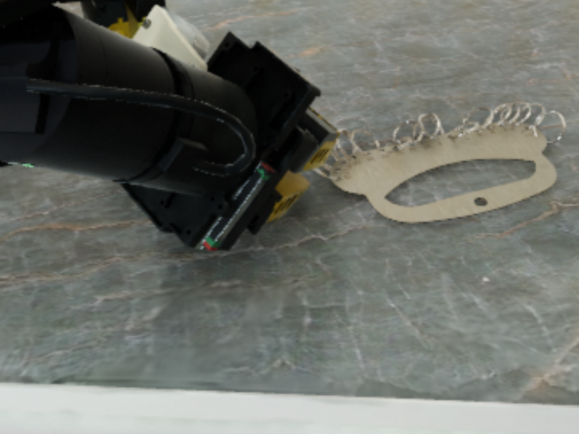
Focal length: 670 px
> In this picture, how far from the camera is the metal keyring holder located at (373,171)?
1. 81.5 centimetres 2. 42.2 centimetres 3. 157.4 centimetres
2
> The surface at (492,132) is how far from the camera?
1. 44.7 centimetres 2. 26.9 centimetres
1
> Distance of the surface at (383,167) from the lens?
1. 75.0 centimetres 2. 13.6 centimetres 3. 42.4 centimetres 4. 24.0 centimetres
3
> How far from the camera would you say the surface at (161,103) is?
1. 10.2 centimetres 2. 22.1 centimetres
2
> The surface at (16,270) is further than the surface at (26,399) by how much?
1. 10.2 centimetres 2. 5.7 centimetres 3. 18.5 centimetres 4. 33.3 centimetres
2
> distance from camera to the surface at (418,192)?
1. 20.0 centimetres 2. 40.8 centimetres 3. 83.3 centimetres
2
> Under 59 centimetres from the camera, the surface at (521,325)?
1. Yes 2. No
1
